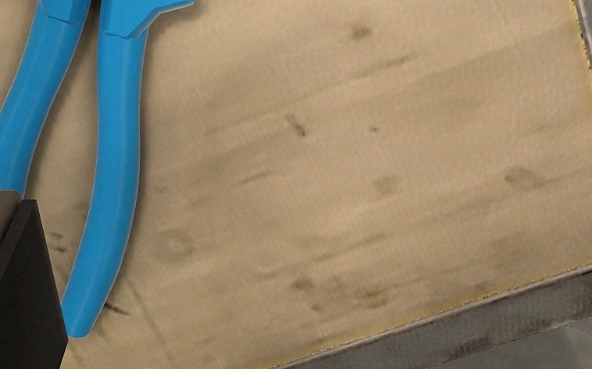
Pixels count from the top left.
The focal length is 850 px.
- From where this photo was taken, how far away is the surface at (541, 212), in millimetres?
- ~283mm.
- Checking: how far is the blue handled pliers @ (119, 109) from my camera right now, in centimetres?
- ~24.7cm.
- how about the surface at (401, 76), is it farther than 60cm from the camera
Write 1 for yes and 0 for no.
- 0
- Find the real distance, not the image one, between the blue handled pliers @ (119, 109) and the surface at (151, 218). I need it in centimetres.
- ~4.7cm.
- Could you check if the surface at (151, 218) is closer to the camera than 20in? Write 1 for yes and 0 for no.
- 1
